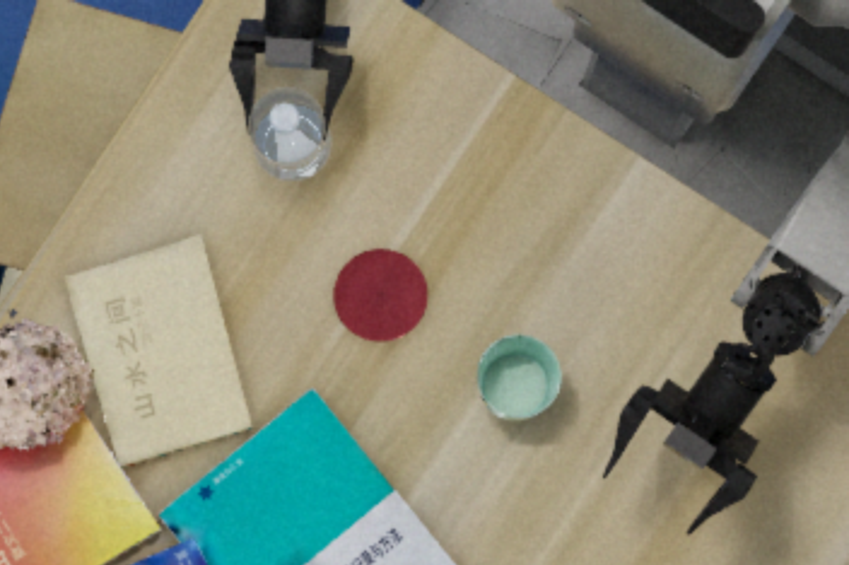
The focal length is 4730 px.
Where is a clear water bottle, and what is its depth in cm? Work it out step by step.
Location: (305, 146)
Opposite edges: (253, 142), (325, 125)
Size in the image = sqrt((325 - 253)^2 + (142 - 125)^2) = 74 px
Physical size ≈ 6.8 cm
Distance from the camera = focal length * physical size / size in the image = 4730 * 6.8 / 74 = 434.6 cm
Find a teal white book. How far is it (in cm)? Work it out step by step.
Location: (290, 525)
Opposite edges: (205, 560), (353, 439)
Size in the image = sqrt((353 - 205)^2 + (560 - 439)^2) = 191 px
Physical size ≈ 18.4 cm
Distance from the camera = focal length * physical size / size in the image = 4730 * 18.4 / 191 = 455.7 cm
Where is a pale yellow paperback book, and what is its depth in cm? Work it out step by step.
Location: (177, 360)
Opposite edges: (132, 256), (187, 449)
Size in the image = sqrt((187 - 132)^2 + (449 - 256)^2) = 201 px
Physical size ≈ 19.4 cm
Distance from the camera = focal length * physical size / size in the image = 4730 * 19.4 / 201 = 456.5 cm
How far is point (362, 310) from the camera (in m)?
4.58
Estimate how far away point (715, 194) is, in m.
5.04
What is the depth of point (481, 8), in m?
5.07
